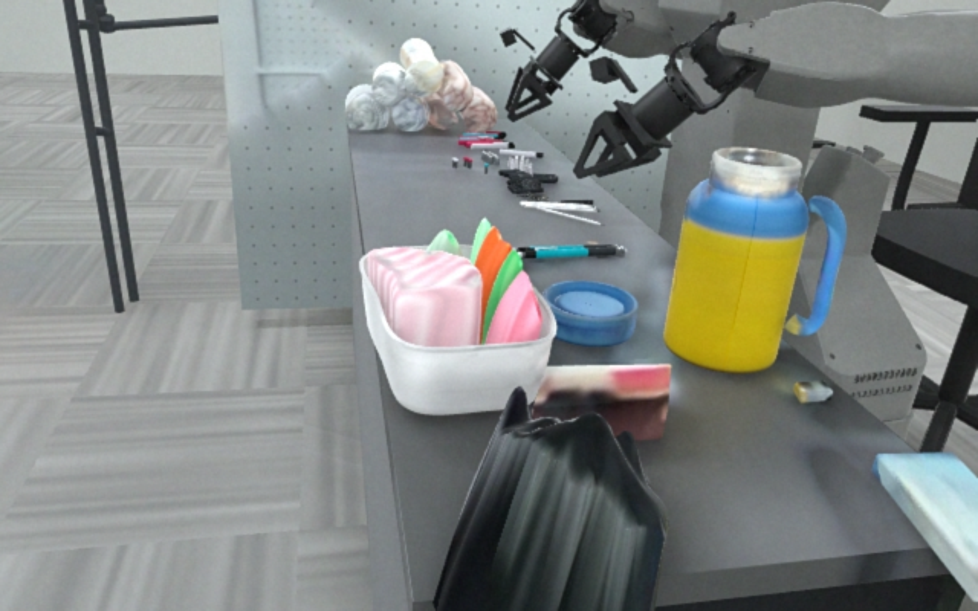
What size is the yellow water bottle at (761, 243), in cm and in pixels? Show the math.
Physical size ≈ 19.6 cm
Endpoints: (739, 374), (777, 152)
Size in the image = √((777 - 739)² + (374 - 152)²) = 225 px
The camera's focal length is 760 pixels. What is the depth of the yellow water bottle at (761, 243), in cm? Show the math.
Distance = focal length × physical size / size in the image = 760 × 19.6 / 225 = 66.2 cm
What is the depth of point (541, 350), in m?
0.57
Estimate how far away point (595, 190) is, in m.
1.21
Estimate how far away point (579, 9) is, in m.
1.26
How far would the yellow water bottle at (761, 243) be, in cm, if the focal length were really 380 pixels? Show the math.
Distance = focal length × physical size / size in the image = 380 × 19.6 / 225 = 33.1 cm
